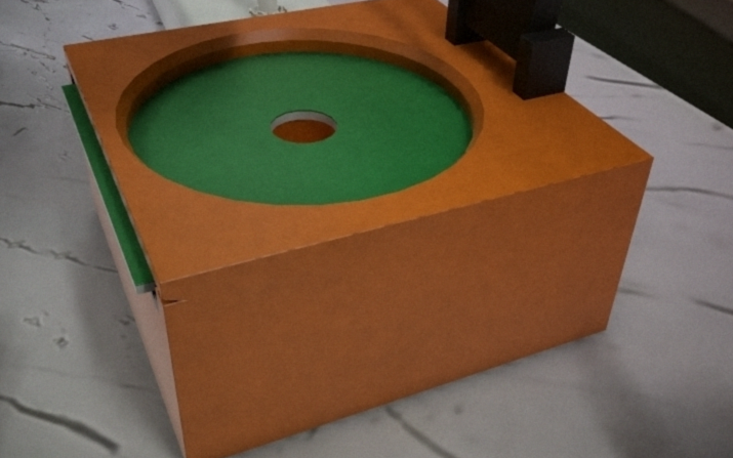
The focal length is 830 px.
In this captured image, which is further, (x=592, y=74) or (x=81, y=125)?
(x=592, y=74)

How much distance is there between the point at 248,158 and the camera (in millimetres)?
282

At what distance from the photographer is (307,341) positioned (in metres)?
0.250

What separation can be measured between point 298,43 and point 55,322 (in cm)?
14.7

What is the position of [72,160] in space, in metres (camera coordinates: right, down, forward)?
(-0.143, -0.033, 0.404)

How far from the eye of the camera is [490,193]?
252mm

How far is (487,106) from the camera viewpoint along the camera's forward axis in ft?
0.971

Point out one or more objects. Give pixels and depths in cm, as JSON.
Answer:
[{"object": "orange box", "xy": [379, 319], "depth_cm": 25.8}]

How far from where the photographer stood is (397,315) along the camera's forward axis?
0.261 meters

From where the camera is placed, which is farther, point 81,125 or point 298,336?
point 81,125

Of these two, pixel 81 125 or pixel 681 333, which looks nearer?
pixel 81 125

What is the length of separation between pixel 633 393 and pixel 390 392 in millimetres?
87

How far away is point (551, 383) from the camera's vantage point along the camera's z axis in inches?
11.67

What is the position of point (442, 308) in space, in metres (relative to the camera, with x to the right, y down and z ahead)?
(0.024, 0.026, 0.268)

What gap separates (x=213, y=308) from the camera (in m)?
0.226

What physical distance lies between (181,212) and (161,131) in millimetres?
66

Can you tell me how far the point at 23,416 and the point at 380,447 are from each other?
120mm

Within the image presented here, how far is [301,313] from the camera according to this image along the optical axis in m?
0.242
